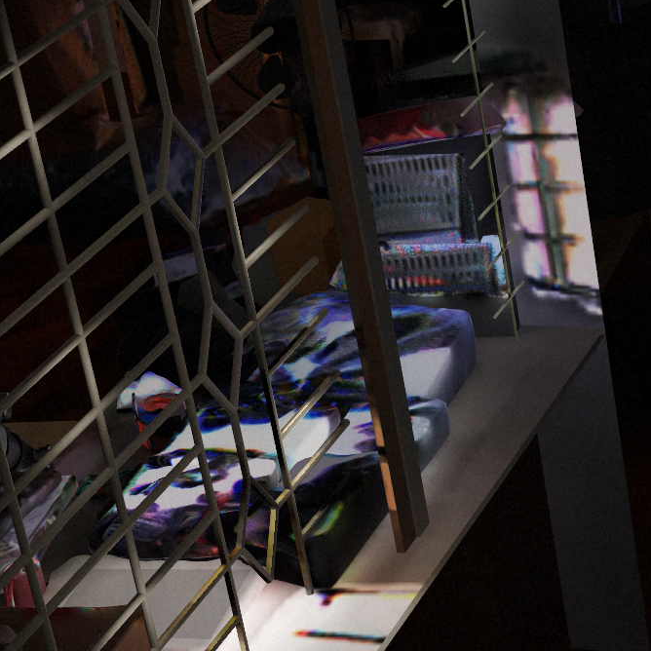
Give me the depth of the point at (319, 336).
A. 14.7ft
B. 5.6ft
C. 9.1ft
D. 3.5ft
A.
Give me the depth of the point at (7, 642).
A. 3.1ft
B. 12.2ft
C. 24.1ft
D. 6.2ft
B.
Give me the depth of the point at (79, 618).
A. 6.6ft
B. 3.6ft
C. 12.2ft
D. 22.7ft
C.
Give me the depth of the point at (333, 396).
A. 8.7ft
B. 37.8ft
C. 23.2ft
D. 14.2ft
D.
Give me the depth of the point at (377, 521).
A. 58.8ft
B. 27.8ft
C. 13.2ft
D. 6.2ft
C.
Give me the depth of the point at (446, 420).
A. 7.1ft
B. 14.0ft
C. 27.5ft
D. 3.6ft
B.
